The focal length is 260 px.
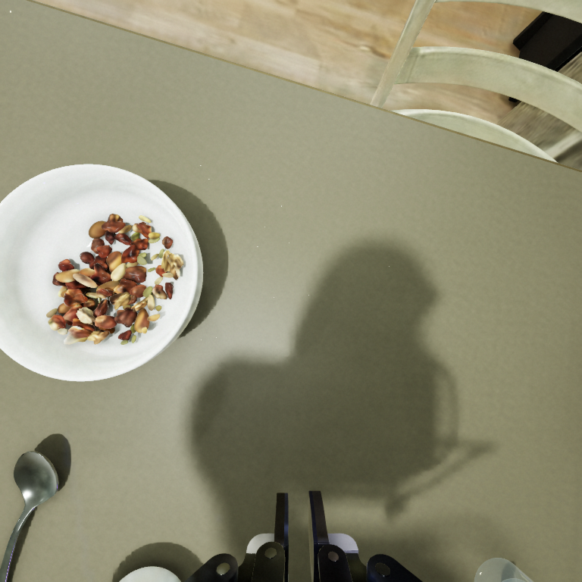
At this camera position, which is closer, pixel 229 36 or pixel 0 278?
pixel 0 278

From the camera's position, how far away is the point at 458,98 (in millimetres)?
1278

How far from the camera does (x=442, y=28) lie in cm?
129.4

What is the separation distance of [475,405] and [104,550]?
0.393 metres

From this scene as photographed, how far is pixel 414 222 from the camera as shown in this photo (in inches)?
10.98

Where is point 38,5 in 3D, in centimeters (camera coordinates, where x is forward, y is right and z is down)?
(27.4, -26.6, -30.1)

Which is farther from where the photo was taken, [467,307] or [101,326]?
[467,307]

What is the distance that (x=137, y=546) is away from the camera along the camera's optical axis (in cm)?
25.0

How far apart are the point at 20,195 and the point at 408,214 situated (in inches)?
13.41

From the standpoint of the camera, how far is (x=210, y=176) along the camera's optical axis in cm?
27.2

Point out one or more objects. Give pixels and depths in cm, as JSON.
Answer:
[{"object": "raisin", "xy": [124, 315], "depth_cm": 23.4}, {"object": "silver spoon", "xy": [27, 474], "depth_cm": 24.3}]

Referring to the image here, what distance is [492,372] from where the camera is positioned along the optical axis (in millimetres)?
274

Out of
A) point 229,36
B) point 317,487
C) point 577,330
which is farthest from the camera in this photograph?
point 229,36

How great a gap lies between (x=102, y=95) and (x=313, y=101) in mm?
221

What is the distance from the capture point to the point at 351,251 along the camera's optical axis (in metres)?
0.274

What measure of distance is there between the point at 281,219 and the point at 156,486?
0.960ft

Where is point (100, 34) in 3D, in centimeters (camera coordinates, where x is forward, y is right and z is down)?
(27.5, -20.2, -27.1)

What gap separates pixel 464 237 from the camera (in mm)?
280
